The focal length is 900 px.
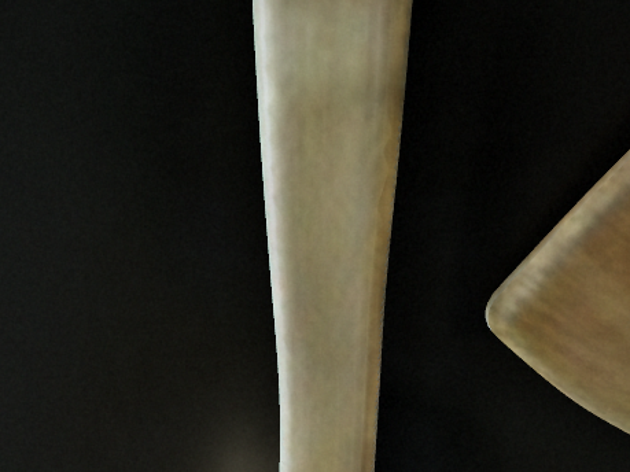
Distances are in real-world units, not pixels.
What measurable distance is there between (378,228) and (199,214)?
0.031 metres

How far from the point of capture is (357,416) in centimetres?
16.3

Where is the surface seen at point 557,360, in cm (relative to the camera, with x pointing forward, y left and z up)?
(15.9, -4.3, -2.2)

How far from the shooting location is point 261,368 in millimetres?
169

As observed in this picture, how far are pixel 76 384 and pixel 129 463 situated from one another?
0.070 ft

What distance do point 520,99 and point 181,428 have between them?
3.55 inches

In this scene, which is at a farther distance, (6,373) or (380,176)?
(6,373)

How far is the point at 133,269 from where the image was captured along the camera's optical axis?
0.159 m

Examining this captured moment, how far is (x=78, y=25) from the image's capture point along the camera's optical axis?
13.9 cm

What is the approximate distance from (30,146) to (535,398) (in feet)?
0.339

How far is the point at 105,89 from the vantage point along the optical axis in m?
0.144

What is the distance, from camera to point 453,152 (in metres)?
0.148

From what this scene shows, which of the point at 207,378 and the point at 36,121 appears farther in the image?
the point at 207,378

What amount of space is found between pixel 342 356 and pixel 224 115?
4.6cm

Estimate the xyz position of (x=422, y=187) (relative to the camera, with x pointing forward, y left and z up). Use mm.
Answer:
(151, -18, 8)

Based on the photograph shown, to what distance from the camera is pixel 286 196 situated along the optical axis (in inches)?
5.63

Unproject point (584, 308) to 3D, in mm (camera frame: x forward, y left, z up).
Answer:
(153, -46, -12)

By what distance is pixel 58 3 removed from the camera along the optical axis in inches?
5.41

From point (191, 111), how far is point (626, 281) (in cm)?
7.7

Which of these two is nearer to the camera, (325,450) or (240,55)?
(240,55)

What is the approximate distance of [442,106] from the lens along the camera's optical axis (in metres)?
0.145
